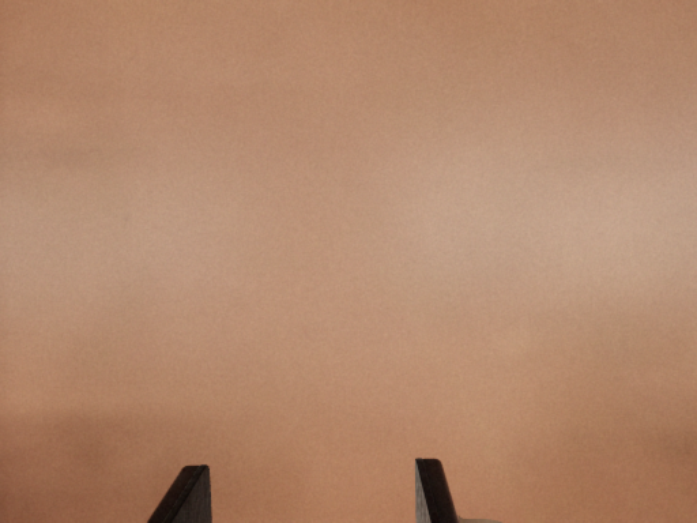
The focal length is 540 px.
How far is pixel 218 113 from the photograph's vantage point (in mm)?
492

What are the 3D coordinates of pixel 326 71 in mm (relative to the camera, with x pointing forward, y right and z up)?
(492, -20, 171)

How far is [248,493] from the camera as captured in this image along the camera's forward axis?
0.464 meters

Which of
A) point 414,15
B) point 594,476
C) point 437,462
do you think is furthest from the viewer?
point 414,15

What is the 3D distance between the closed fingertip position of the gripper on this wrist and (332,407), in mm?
315

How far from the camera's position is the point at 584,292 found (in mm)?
468

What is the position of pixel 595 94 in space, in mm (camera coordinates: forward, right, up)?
(481, 218, 147)

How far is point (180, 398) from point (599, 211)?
398 mm

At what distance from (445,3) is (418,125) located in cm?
11.6

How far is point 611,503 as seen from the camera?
0.453m

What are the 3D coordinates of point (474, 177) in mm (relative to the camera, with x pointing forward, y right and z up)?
(479, 111, 74)

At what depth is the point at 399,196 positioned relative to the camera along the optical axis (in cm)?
48.0

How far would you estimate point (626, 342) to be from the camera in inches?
18.22

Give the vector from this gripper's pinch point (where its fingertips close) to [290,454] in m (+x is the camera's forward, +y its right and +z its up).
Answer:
(0.307, -0.040, -0.099)

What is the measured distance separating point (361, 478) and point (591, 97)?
38.7 centimetres

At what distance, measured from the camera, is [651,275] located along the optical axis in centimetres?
46.7

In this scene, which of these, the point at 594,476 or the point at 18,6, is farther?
the point at 18,6

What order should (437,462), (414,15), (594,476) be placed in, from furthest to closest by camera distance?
1. (414,15)
2. (594,476)
3. (437,462)

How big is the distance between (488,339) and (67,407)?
0.370m

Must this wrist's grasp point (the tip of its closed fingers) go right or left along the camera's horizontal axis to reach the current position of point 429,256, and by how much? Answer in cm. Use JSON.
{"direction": "right", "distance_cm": 8.1}

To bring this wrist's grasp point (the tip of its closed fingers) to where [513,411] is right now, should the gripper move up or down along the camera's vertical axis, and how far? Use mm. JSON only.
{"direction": "down", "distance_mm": 62}

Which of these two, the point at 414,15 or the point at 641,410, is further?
the point at 414,15

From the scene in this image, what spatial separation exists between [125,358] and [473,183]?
0.341m

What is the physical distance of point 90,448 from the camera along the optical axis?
472 millimetres

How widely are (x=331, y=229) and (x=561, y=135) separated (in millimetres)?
219

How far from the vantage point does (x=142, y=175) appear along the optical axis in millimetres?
490
